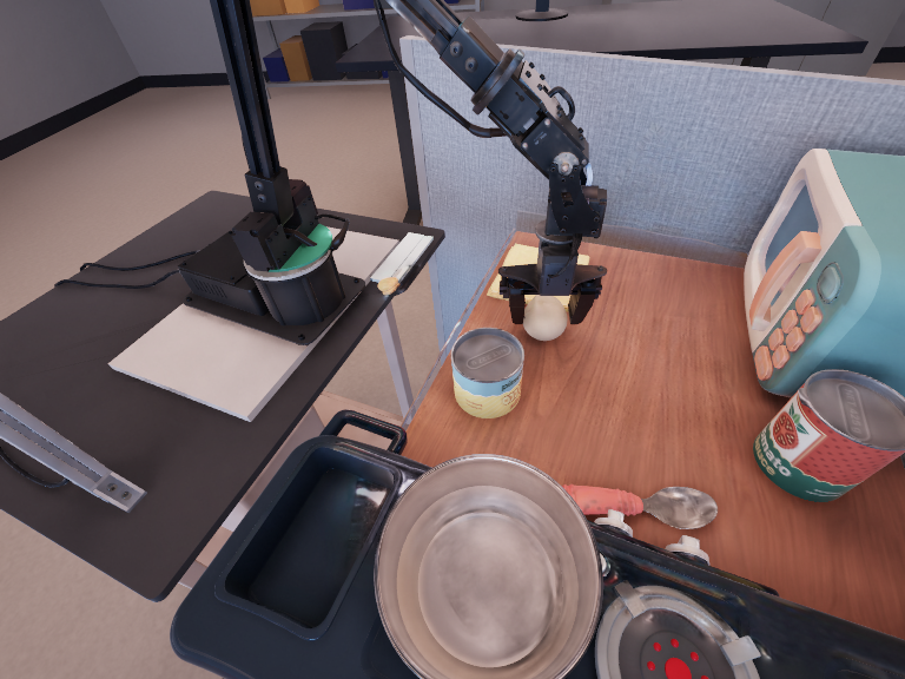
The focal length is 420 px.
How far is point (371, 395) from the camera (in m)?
1.312
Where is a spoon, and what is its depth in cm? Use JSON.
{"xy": [704, 511], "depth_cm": 31.4}
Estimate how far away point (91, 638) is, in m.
0.906
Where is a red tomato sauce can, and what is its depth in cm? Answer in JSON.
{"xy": [847, 463], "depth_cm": 28.1}
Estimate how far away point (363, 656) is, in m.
0.236
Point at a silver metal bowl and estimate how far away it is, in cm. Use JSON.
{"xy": [456, 552], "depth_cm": 26.5}
